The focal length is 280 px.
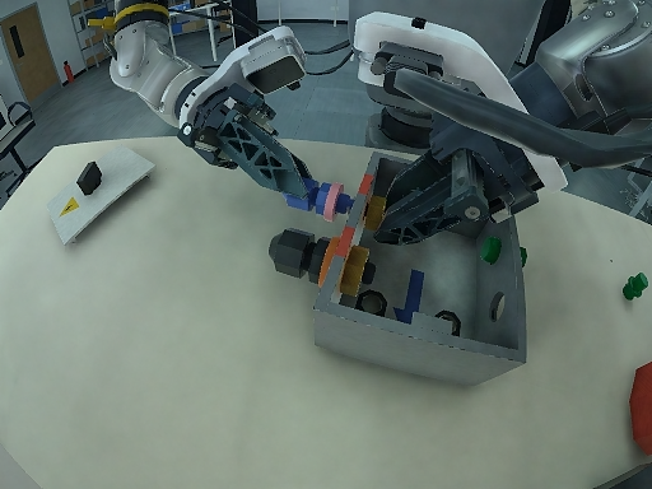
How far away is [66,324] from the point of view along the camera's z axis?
16.0cm

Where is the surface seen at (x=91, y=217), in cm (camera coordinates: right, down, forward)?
(-23.0, -2.7, 21.2)

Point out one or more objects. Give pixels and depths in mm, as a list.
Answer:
- cover (66, 204): 224 mm
- big black gland (289, 259): 157 mm
- plug (488, 252): 169 mm
- small nut (375, 219): 180 mm
- small gland (313, 187): 192 mm
- big nut (350, 276): 151 mm

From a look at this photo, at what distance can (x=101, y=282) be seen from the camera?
186 millimetres

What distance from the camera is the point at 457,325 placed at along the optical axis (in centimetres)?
17.4

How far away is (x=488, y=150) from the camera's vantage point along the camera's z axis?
10.1 centimetres

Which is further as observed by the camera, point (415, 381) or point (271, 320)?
point (271, 320)

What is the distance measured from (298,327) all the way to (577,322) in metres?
0.24

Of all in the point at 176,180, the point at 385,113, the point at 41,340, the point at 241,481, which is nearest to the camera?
the point at 241,481

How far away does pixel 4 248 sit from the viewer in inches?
7.78

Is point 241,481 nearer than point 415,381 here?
Yes

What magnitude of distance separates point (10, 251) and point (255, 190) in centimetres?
33.7

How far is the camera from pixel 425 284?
193mm

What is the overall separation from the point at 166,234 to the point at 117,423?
0.16 metres

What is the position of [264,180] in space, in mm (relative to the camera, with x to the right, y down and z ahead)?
(-41, -43, 182)

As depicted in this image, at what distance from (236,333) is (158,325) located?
5.9cm

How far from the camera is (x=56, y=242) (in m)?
0.21

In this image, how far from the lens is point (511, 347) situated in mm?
117
